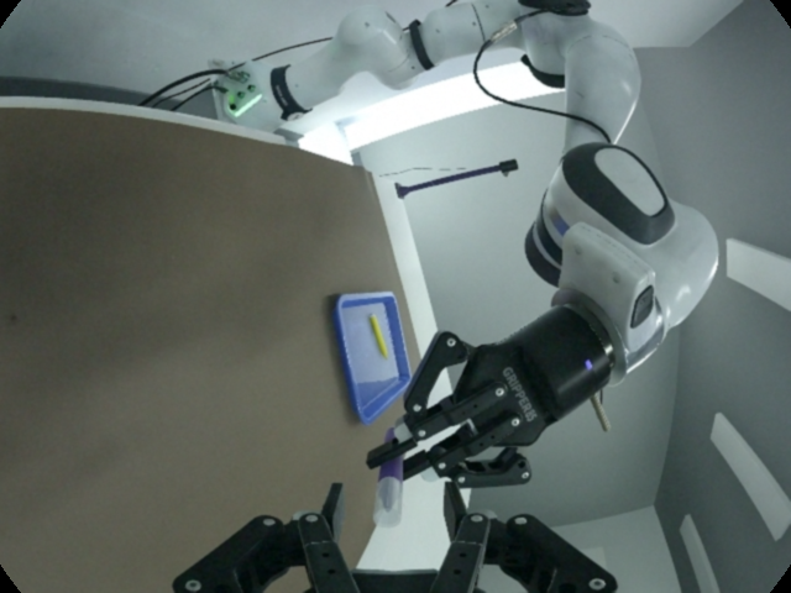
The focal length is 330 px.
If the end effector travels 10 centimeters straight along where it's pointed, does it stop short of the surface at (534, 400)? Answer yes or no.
no
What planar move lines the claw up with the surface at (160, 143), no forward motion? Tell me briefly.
Adjust 28.9 centimeters left and 30.6 centimeters up.
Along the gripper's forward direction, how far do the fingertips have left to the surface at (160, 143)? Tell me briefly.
Around 12.3 centimeters to go.
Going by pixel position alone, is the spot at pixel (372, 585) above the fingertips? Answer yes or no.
No.
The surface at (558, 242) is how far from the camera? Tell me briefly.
Roughly 27.8 centimeters.
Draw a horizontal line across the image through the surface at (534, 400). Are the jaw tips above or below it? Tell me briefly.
In the image, the jaw tips are below the surface at (534, 400).
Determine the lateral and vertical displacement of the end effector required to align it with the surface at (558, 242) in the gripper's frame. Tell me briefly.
Move the gripper 15.2 centimeters right and 16.7 centimeters up.
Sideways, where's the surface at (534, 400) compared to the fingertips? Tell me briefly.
9.6 centimeters right, more or less.
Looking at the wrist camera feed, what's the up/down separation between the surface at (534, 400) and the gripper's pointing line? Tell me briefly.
You need 4.0 centimeters up.
